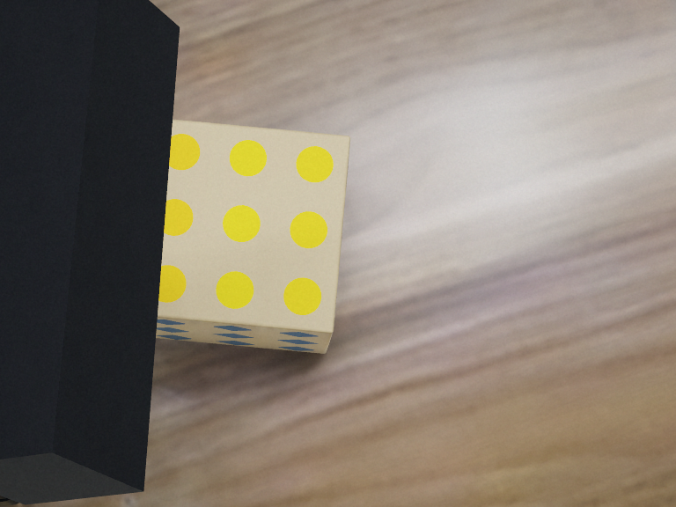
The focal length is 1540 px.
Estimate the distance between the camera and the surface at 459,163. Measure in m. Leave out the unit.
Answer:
0.488
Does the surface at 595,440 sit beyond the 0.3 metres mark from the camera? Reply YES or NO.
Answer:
YES.
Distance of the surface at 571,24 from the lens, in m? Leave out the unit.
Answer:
0.497
